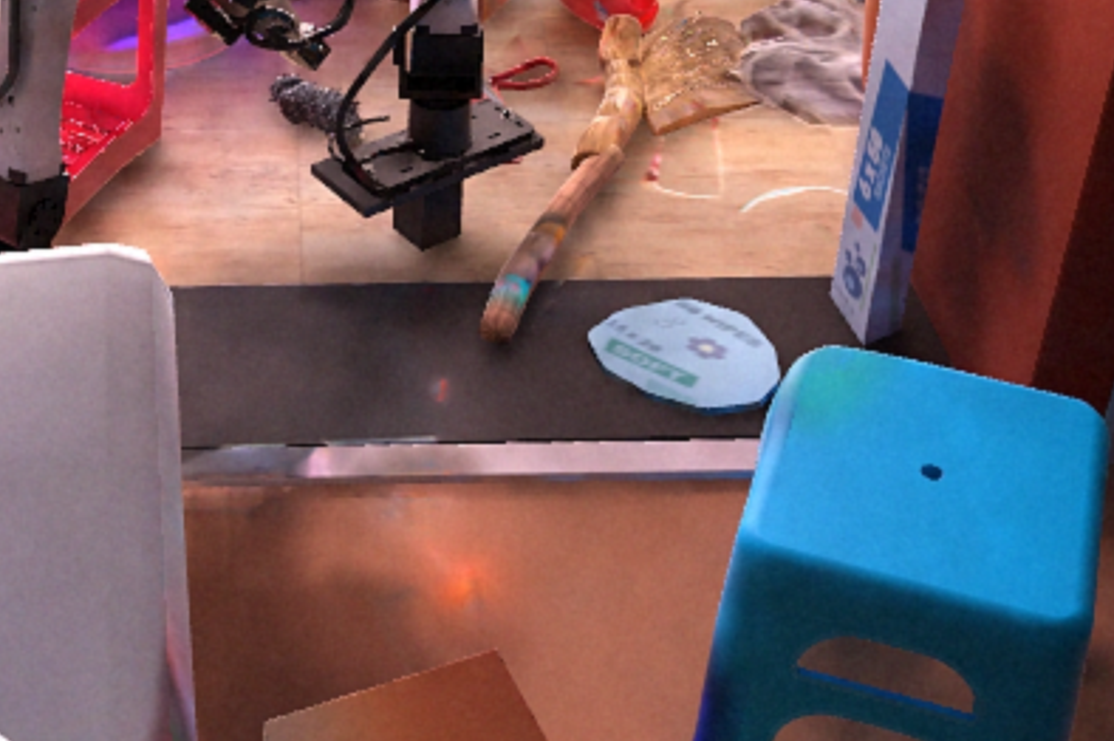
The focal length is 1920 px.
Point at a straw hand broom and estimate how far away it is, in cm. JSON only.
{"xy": [654, 69], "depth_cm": 218.7}
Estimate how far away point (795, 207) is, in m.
2.03
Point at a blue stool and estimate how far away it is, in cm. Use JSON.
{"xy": [928, 490], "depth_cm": 136.6}
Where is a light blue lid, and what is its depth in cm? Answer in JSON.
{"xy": [671, 357], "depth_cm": 179.5}
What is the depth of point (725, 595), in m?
1.36
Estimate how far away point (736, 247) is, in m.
1.97
